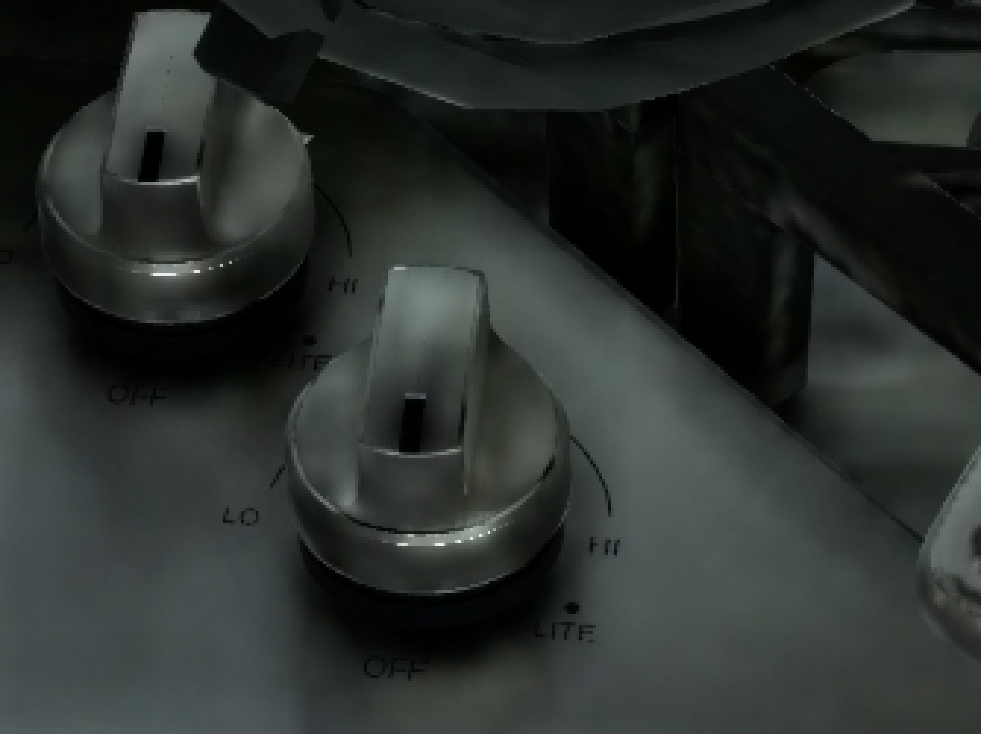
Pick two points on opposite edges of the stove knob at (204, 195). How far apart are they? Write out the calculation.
Real size ≈ 4.3 cm
Edges: (76, 111), (302, 260)
Size in pixels = √((302 − 76)² + (260 − 111)²) = 271 px
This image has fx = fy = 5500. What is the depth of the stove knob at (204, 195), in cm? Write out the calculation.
Distance from the camera = focal length × real size ÷ size in pixels = 5500 × 4.3 ÷ 271 = 87.3 cm
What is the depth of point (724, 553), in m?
0.83
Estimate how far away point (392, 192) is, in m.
0.88
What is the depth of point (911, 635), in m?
0.82
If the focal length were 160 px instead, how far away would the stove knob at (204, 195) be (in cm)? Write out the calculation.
Distance from the camera = focal length × real size ÷ size in pixels = 160 × 4.3 ÷ 271 = 2.5 cm
